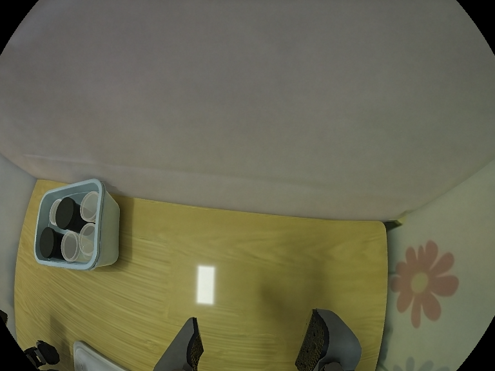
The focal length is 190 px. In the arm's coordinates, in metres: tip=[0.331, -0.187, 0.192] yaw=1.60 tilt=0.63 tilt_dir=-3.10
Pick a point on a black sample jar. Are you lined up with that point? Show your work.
Black sample jar: pixel (51, 247)
Where the gripper would land if lowered vertically: (250, 290)
Gap right in the picture ≈ -0.364 m
Gap up in the picture ≈ 0.020 m
Picture right, in the arm's axes = (cos(yaw), sin(yaw)) = (cos(1.60), sin(1.60)) = (-0.029, 1.000)
Picture up, in the arm's axes = (-sin(yaw), cos(yaw)) = (-1.000, -0.029)
Move = gap right × picture right + gap up × picture up = -0.364 × (-0.029, 1.000) + 0.020 × (-1.000, -0.029) = (-0.009, -0.365) m
Target = tip + move = (0.331, -0.187) + (-0.009, -0.365) = (0.322, -0.552) m
Distance to move = √((-0.009)² + (-0.365)²) = 0.365 m
Lined up (within 0.02 m)? 0.365 ≥ 0.02, so no
